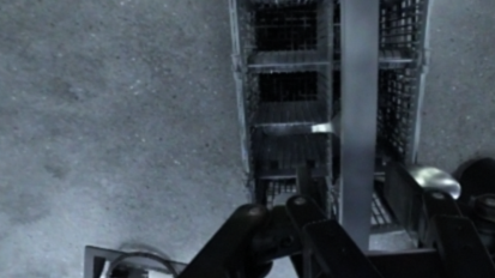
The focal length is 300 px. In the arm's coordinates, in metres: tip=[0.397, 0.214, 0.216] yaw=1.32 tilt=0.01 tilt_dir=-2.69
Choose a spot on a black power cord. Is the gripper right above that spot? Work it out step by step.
Black power cord: at (115, 273)
Spot straight below the gripper: (315, 107)
Gap right in the picture ≈ -0.302 m
Gap up in the picture ≈ -0.252 m
Picture right, in the arm's axes = (cos(yaw), sin(yaw)) = (cos(1.32), sin(1.32)) = (0.248, 0.969)
Picture up, in the arm's axes = (-sin(yaw), cos(yaw)) = (-0.969, 0.248)
Move = gap right · picture right + gap up · picture up = -0.302 · (0.248, 0.969) + (-0.252) · (-0.969, 0.248) = (0.169, -0.355) m
New position = tip + move = (0.397, 0.214) + (0.169, -0.355) = (0.566, -0.141) m
Distance to move = √(0.169² + (-0.355)²) = 0.393 m
Lined up (within 0.02 m)? 0.393 ≥ 0.02, so no
